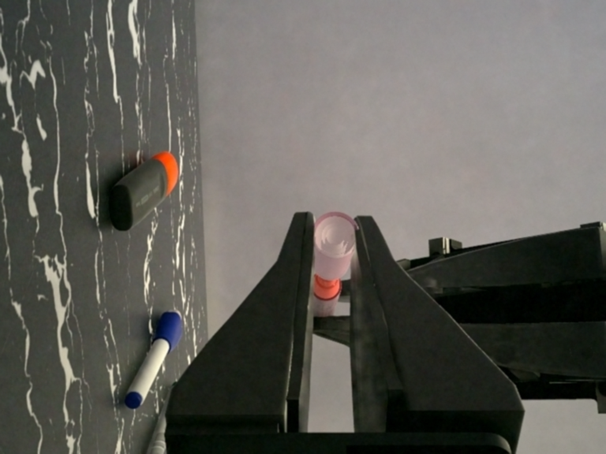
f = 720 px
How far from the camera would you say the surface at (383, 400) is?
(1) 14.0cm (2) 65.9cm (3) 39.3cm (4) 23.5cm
1
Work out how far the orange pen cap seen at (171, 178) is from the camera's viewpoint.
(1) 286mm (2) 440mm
2
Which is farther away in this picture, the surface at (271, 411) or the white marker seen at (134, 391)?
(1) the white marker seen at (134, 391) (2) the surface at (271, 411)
1
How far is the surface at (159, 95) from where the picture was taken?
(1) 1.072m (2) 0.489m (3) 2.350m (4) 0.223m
2
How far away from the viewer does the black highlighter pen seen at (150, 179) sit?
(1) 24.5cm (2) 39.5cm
2
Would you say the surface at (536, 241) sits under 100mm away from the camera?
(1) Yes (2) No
2
